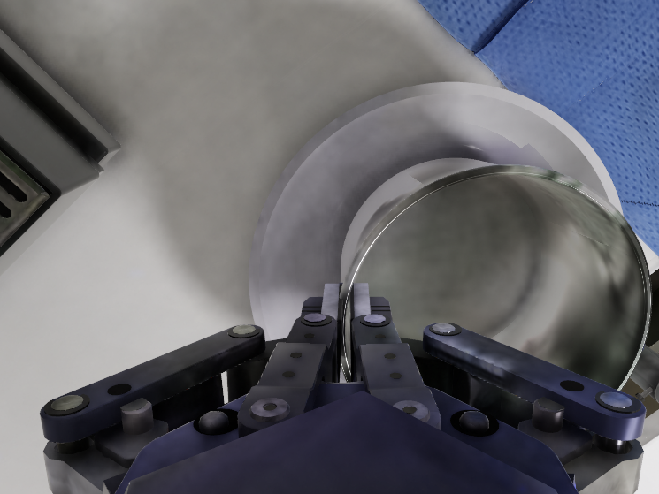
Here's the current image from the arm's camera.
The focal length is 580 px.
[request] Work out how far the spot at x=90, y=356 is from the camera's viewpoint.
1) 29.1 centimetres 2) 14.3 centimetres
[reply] 1)
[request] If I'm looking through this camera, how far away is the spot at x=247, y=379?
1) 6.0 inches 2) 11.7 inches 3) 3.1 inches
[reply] 1)
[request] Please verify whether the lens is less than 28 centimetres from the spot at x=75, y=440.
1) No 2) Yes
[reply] 2)
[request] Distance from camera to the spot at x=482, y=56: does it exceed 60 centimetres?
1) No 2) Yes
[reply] 1)
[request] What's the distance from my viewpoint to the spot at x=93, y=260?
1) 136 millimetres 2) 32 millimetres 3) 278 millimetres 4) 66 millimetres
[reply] 3)
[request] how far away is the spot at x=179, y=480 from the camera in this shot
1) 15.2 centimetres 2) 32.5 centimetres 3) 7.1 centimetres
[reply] 3)
